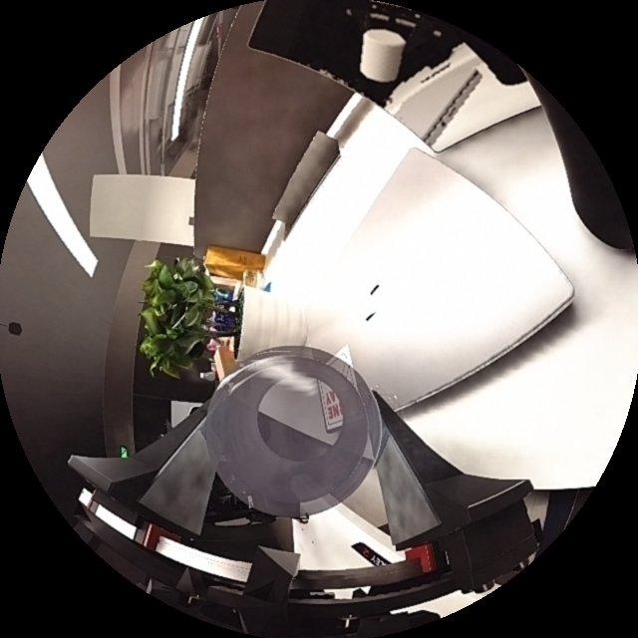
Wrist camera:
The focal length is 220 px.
Depth to the surface at [422, 348], please. [m]
The image puts the surface at [422, 348] at a depth of 0.171 m.
Depth to the grey tumbler near [327, 419], please. [m]
The image puts the grey tumbler near [327, 419] at a depth of 0.076 m.
Depth to the green plant near [180, 328], please. [m]
The image puts the green plant near [180, 328] at a depth of 0.371 m.
Depth to the laptop near [379, 307], please. [m]
The image puts the laptop near [379, 307] at a depth of 0.227 m.
Depth to the surface at [349, 268], please. [m]
The image puts the surface at [349, 268] at a depth of 0.288 m.
Depth to the surface at [318, 230], please. [m]
The image puts the surface at [318, 230] at a depth of 0.461 m.
For the surface at [343, 213] and the surface at [537, 361], how much farther from the camera is the first? [m]
From the camera, the surface at [343, 213] is more distant than the surface at [537, 361] by 0.271 m.
